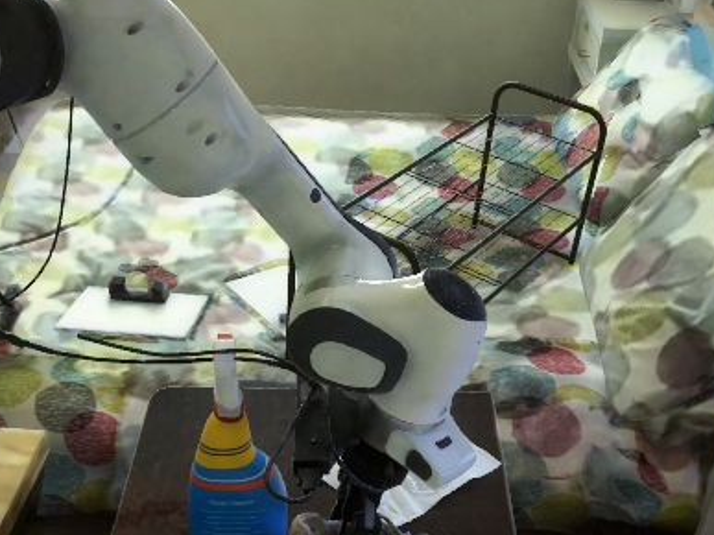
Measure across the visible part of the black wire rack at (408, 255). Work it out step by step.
Actual size ≈ 34.3 cm
Edges: (452, 136), (542, 255)
Size in the image = √((542 − 452)² + (255 − 136)²) = 149 px
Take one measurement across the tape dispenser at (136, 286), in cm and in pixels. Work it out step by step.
Actual size ≈ 13.7 cm
Edges: (109, 284), (169, 289)
Size in the image = √((169 − 109)² + (289 − 284)²) = 60 px
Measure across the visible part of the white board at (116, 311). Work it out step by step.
Actual size ≈ 29.5 cm
Edges: (68, 308), (197, 318)
Size in the image = √((197 − 68)² + (318 − 308)²) = 129 px
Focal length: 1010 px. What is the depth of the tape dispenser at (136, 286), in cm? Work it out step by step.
Distance = focal length × actual size ÷ size in the image = 1010 × 13.7 ÷ 60 = 230.6 cm
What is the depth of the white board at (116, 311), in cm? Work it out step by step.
Distance = focal length × actual size ÷ size in the image = 1010 × 29.5 ÷ 129 = 231.0 cm
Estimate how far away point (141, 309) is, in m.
2.285
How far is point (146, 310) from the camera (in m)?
2.279
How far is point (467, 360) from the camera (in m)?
0.928
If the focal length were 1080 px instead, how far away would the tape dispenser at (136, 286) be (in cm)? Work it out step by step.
Distance = focal length × actual size ÷ size in the image = 1080 × 13.7 ÷ 60 = 246.6 cm
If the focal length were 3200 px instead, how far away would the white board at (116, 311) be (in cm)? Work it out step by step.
Distance = focal length × actual size ÷ size in the image = 3200 × 29.5 ÷ 129 = 731.8 cm
